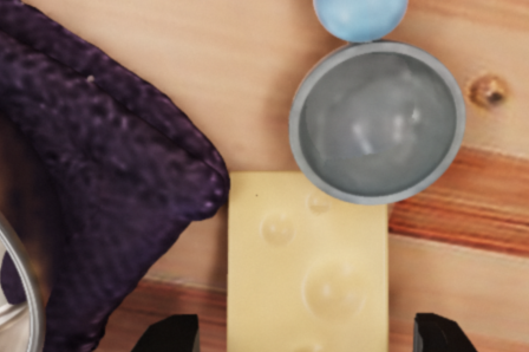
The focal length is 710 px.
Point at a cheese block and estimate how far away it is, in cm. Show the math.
Position in the image: (313, 245)
Endpoints: (227, 294), (388, 294)
Apparent size = 388 − 227 = 161 px
Real size ≈ 3.8 cm
Distance = focal length × real size / apparent size = 710 × 3.8 / 161 = 16.8 cm
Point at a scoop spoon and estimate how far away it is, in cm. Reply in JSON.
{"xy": [381, 97], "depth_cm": 15.8}
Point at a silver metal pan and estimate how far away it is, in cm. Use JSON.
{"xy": [4, 186], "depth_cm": 13.7}
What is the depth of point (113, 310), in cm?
19.0
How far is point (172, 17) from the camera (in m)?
0.152
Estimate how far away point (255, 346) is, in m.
0.166
